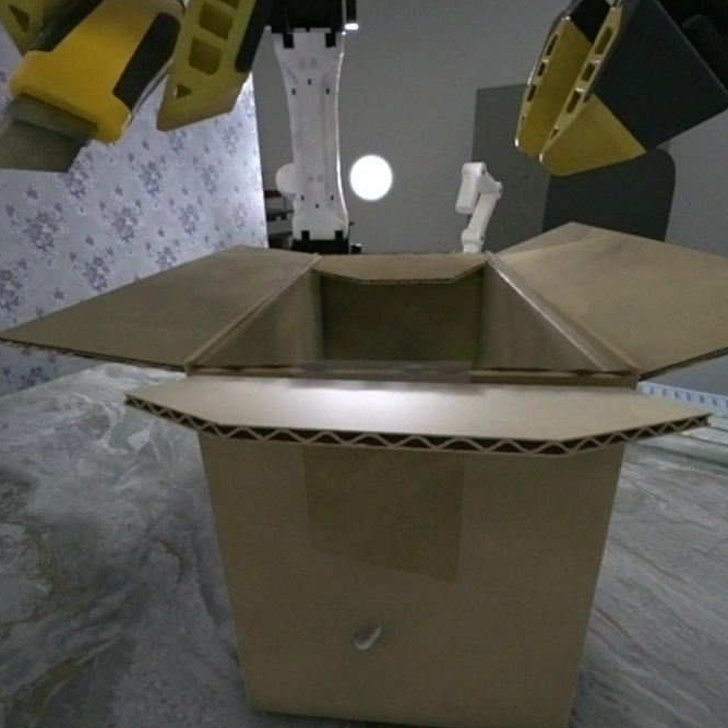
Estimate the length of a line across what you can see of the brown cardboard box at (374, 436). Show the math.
Real size ≈ 25.9 cm
Endpoints: (349, 719), (391, 250)
Size in the image = √((391 - 349)² + (719 - 250)²) = 471 px
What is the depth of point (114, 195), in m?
0.654
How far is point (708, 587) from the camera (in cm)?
24.8
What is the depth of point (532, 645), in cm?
16.3
